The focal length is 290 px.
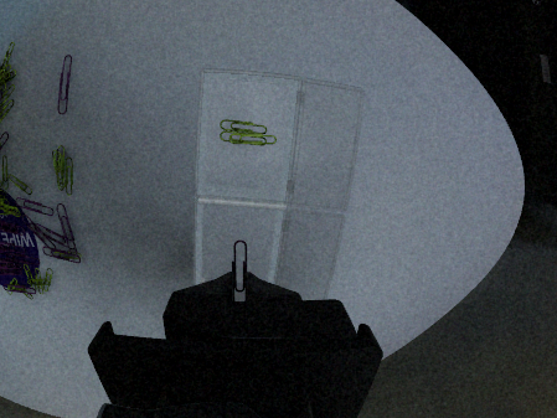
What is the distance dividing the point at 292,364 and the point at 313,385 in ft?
0.045

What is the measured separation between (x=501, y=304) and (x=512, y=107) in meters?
0.570

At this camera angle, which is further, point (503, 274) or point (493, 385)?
point (503, 274)

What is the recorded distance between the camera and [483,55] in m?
0.691

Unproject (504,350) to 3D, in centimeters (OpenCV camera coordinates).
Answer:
(37.7, 21.8, 33.3)

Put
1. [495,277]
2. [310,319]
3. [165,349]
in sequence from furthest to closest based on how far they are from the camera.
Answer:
[495,277], [310,319], [165,349]

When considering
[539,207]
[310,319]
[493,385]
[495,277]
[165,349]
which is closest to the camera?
[165,349]

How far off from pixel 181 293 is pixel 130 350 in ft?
0.112

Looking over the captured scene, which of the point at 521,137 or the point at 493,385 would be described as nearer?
the point at 493,385

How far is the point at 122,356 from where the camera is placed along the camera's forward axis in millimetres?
76

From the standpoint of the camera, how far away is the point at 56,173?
182mm

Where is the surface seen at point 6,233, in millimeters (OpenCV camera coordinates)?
(-267, 20, 194)

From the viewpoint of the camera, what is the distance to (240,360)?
80mm

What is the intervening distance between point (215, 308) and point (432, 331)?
0.454 meters

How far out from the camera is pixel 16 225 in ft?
0.636

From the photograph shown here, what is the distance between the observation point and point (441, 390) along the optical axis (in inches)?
11.84

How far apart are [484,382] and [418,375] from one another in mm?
106

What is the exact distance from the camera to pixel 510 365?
0.301 meters

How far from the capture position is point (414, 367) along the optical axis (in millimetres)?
351

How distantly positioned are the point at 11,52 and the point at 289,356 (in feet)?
0.989

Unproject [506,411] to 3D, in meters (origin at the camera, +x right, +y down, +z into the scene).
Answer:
(0.315, 0.255, 0.232)

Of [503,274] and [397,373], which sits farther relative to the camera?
[503,274]

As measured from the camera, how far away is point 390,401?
308 millimetres
